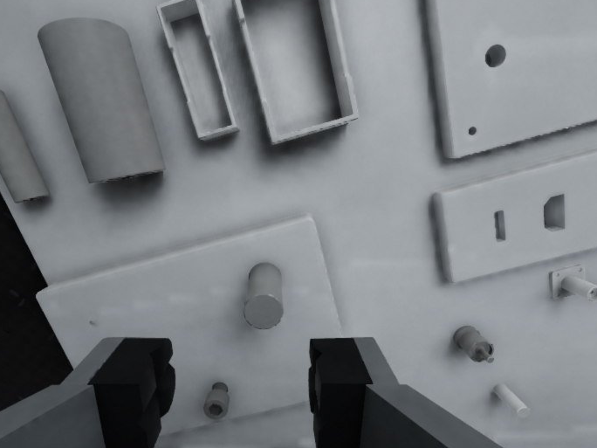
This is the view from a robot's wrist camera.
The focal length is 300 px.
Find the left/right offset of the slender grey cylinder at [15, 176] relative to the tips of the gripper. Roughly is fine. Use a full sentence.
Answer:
The lateral shift required before the jaws line up with the slender grey cylinder at [15, 176] is 0.11 meters to the left.
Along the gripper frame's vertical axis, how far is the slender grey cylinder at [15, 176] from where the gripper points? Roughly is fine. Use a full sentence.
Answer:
The up/down offset of the slender grey cylinder at [15, 176] from the tool axis, in gripper coordinates, is 0.04 meters up.
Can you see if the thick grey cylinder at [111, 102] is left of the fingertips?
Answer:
Yes
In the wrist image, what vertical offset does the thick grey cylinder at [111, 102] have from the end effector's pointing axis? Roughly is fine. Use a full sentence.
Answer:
In the wrist camera image, the vertical offset of the thick grey cylinder at [111, 102] from the gripper's pointing line is 0.07 meters up.
